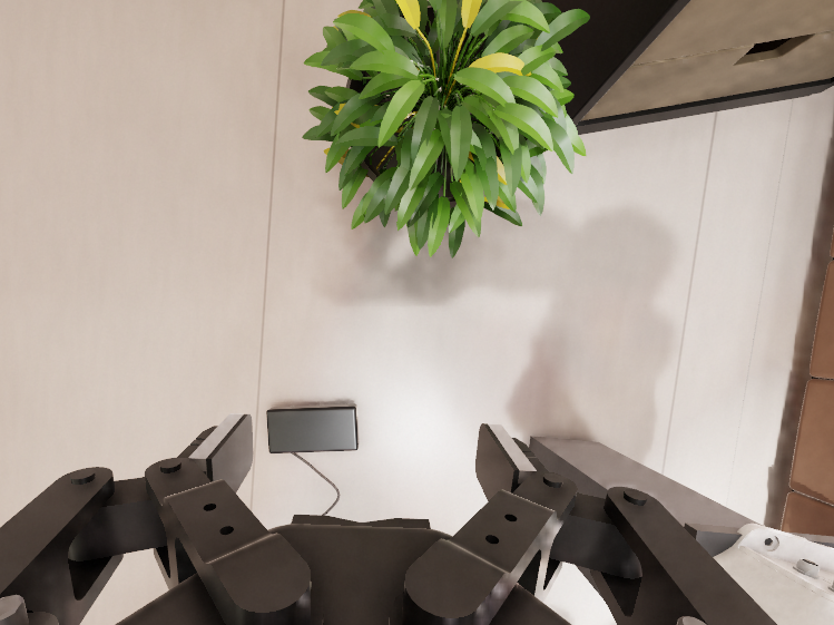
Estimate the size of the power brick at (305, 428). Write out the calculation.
True size ≈ 18.1 cm
Edge pixels: (267, 430), (358, 426)
Apparent size = sqrt((358 - 267)^2 + (430 - 426)^2) = 91 px
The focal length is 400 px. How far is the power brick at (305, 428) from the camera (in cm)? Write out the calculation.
Distance = focal length * true size / apparent size = 400 * 18.1 / 91 = 79.6 cm
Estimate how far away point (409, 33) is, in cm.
50.2
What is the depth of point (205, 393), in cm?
82.7
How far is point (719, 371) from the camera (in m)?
0.81
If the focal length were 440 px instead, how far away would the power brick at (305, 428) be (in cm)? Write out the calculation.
Distance = focal length * true size / apparent size = 440 * 18.1 / 91 = 87.5 cm
